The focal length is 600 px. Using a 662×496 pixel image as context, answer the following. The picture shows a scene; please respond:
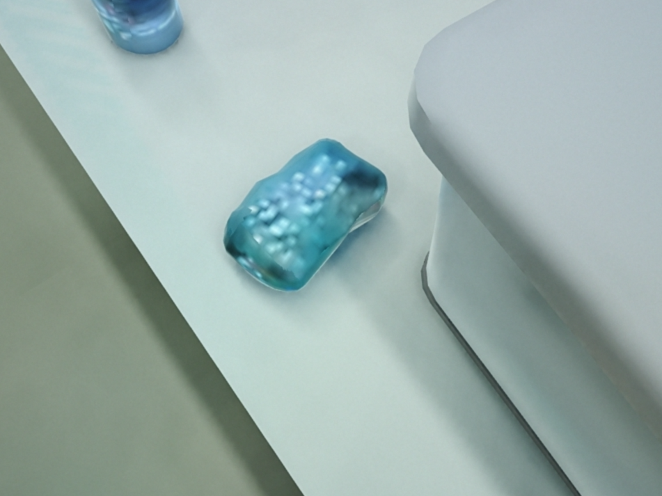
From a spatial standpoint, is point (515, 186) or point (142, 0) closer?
point (515, 186)

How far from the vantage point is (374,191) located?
44.0 cm

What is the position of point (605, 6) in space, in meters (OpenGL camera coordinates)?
(0.117, 0.103, -0.252)

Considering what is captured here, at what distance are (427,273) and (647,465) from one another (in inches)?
8.15

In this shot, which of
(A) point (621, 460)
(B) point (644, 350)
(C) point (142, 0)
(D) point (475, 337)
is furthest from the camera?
(C) point (142, 0)

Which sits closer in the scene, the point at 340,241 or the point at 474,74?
the point at 474,74

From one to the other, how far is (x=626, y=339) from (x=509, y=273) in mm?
92

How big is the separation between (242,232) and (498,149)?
0.231 metres

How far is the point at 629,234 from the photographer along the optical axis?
216 millimetres

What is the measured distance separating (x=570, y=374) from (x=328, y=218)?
194 millimetres

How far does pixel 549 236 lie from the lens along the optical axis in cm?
21.8

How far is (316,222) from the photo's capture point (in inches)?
16.65

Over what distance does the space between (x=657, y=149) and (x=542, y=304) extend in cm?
8.9

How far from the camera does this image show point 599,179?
0.733 ft

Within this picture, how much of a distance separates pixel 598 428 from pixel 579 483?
10.6 centimetres

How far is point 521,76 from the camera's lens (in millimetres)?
238

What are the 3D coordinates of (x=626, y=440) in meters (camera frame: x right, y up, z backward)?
(0.143, -0.093, -0.289)

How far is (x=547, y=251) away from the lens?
0.720ft

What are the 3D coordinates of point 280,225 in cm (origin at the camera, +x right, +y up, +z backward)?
(-3.6, 1.6, -41.8)

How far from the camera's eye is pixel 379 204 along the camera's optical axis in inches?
17.58

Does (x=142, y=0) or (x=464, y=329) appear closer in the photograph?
(x=464, y=329)

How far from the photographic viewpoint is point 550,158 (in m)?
0.226

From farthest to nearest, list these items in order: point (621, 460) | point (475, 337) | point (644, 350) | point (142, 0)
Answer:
point (142, 0)
point (475, 337)
point (621, 460)
point (644, 350)
